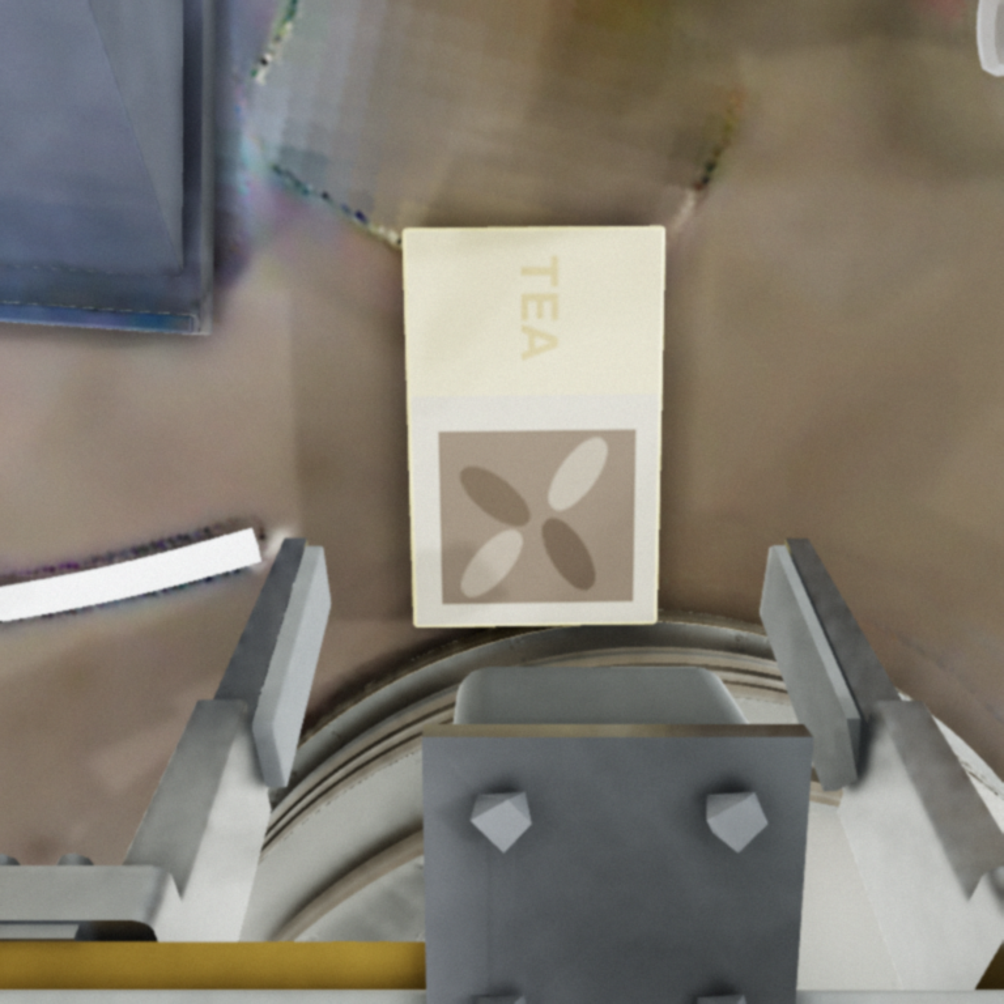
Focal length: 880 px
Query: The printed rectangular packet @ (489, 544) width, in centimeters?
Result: 5.7 centimetres.
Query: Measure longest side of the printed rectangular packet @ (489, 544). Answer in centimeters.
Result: 8.9 centimetres.
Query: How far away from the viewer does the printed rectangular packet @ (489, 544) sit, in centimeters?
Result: 20.3 centimetres.
